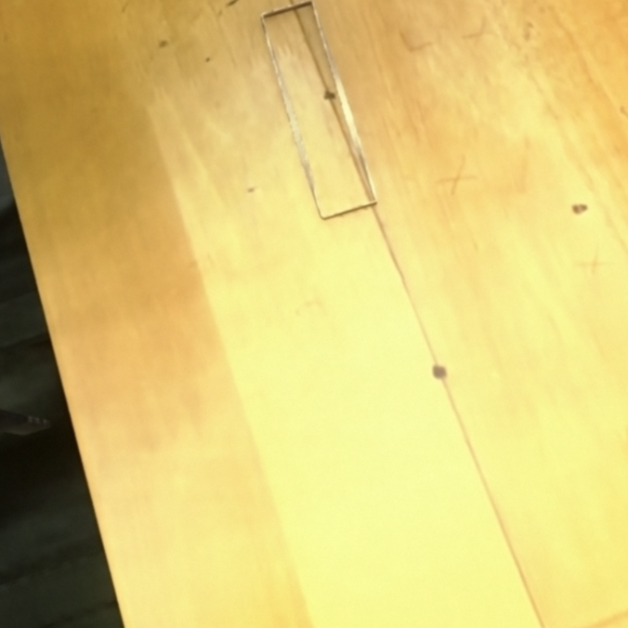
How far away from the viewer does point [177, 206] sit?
12.4 inches.
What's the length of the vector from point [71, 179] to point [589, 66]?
8.9 inches.
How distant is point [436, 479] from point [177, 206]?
6.0 inches.
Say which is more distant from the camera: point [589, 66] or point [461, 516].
Point [589, 66].
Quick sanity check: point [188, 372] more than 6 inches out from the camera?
Yes.
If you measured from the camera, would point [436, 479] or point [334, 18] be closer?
Point [436, 479].
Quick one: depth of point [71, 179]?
12.7 inches.
